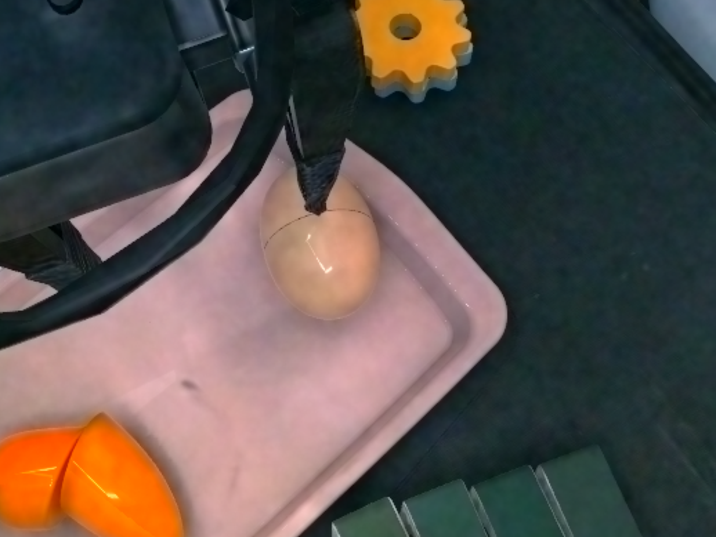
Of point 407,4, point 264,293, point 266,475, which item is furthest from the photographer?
point 407,4

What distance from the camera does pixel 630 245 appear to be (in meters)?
0.443

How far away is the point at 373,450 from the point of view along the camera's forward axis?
0.391 m

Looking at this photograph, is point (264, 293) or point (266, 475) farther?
point (264, 293)

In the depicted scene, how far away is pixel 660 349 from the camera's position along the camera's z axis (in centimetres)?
42.4

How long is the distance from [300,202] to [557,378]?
0.118m

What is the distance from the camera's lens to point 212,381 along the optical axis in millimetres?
410

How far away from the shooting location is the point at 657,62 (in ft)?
1.577

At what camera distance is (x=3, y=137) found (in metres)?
0.161

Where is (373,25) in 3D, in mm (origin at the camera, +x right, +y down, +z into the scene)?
(6, -100, 461)

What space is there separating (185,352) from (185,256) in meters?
0.041

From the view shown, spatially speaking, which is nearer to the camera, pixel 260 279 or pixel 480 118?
pixel 260 279

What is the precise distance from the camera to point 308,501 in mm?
382

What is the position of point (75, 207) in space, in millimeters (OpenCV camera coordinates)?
(-46, -10, 179)

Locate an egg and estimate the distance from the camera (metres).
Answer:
(304, 265), 0.391 metres

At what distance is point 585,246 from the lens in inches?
17.40

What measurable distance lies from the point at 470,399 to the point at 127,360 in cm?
12.9

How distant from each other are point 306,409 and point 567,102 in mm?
174
